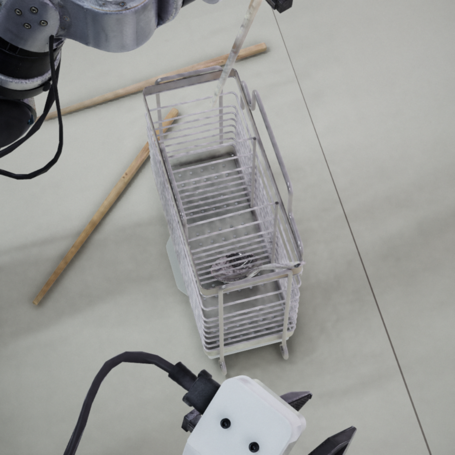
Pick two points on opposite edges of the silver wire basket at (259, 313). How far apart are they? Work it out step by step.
Real size ≈ 23.9 cm
Edge pixels: (201, 68), (254, 348)
Size in the image = √((254 − 201)² + (348 − 68)²) = 285 px
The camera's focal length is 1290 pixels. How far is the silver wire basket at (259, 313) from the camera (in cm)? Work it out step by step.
Distance from the camera = focal length × real size / size in the image = 1290 × 23.9 / 285 = 108.2 cm
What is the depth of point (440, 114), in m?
1.245
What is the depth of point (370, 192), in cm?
120.1
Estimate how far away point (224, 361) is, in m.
1.096
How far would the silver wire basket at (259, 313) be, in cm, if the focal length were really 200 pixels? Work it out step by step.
Distance from the camera = focal length × real size / size in the image = 200 × 23.9 / 285 = 16.8 cm
